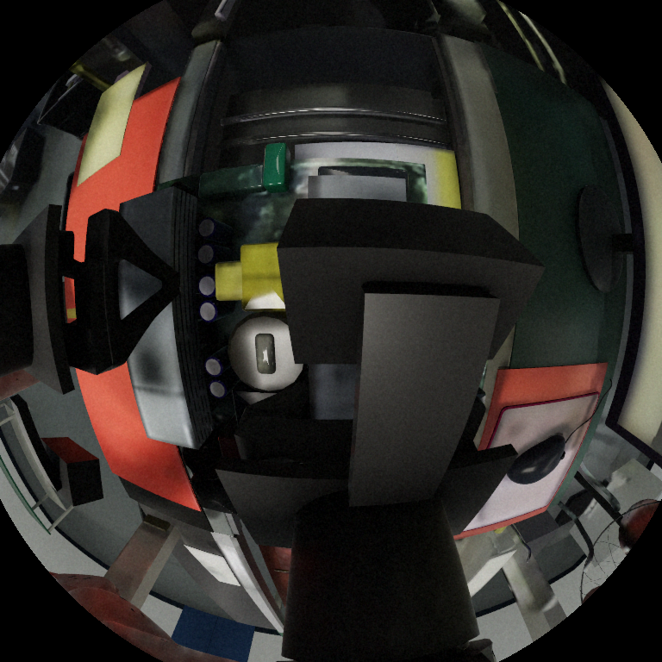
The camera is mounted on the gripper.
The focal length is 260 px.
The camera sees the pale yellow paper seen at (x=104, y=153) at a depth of 0.209 meters.
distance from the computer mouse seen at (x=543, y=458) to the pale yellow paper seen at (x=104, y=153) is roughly 0.780 meters
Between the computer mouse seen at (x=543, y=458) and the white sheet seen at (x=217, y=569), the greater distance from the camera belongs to the white sheet.
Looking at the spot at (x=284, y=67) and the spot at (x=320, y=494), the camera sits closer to the spot at (x=320, y=494).
